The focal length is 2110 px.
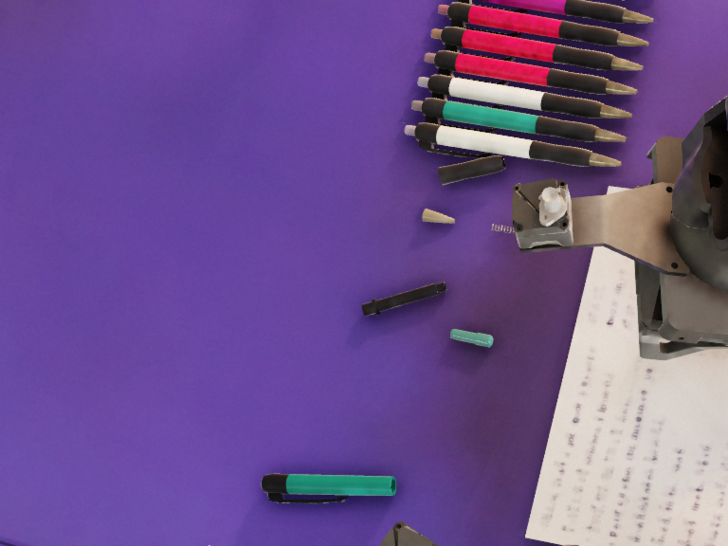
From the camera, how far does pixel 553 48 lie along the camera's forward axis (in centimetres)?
127.4

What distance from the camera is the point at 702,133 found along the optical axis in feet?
3.148

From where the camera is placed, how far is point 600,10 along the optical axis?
50.23 inches

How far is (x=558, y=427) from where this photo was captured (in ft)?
3.865

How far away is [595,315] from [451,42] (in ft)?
0.692

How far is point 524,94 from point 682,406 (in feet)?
0.736

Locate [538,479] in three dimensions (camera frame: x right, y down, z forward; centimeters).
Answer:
(9.7, 11.4, 116.9)

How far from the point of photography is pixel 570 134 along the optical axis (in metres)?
1.248

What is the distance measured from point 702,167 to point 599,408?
0.259 meters

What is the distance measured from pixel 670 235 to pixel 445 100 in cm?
32.7

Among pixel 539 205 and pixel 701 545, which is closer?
pixel 539 205

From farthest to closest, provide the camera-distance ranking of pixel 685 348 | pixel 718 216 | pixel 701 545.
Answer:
pixel 701 545
pixel 685 348
pixel 718 216

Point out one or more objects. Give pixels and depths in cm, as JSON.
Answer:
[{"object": "green pen barrel", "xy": [309, 484], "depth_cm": 120.3}, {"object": "pink pen", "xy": [533, 72], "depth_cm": 127.2}, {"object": "white pen", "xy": [590, 107], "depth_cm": 124.9}]

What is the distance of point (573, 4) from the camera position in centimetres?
128.4

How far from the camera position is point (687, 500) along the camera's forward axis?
1.135m

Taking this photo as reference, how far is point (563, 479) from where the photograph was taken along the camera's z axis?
1.164 m

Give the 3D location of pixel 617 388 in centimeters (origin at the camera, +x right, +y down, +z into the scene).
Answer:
(14.1, 6.4, 117.7)

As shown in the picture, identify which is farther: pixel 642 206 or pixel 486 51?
pixel 486 51
